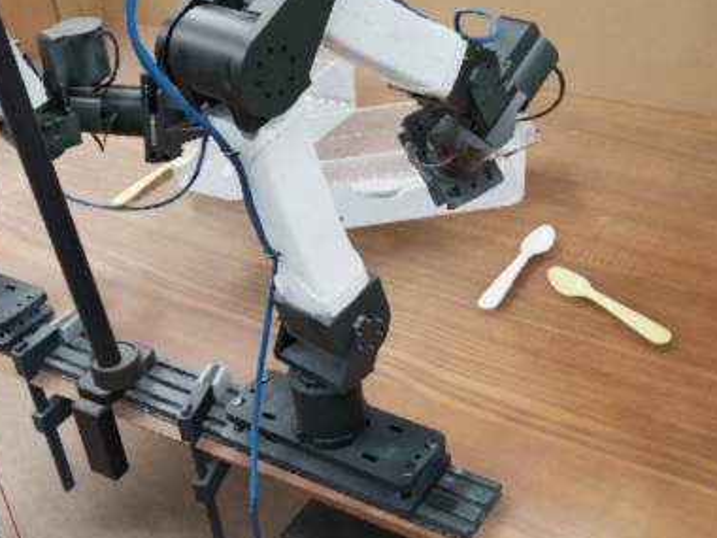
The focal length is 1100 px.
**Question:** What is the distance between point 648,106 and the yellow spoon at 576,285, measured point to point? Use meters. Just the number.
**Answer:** 0.44

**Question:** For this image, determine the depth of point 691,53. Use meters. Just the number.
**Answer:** 1.43

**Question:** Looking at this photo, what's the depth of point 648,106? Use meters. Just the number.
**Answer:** 1.51

